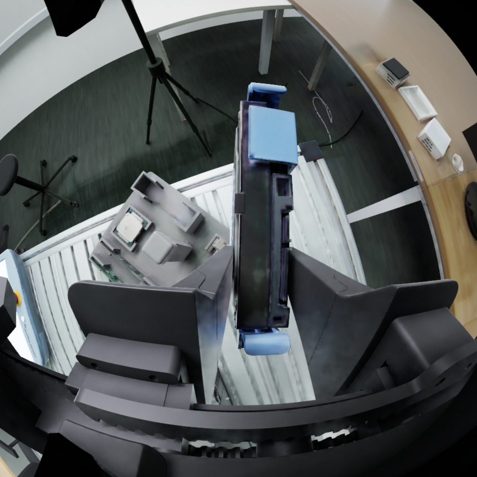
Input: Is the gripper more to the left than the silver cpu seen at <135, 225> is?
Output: No
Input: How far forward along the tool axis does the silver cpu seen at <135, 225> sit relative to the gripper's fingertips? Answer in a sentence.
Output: Along where the gripper points, the separation between its tips and the silver cpu seen at <135, 225> is 10 inches.
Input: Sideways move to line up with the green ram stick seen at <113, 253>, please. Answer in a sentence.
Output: With respect to the gripper tips, the lateral displacement of the green ram stick seen at <113, 253> is 9 inches to the left.
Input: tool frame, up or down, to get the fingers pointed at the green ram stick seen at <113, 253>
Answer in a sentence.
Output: In the gripper's own frame, the vertical direction toward the green ram stick seen at <113, 253> is down.
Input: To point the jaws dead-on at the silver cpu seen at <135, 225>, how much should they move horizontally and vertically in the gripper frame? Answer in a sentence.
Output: The in-plane displacement from the gripper axis to the silver cpu seen at <135, 225> amounts to 7 inches to the left and 3 inches down.
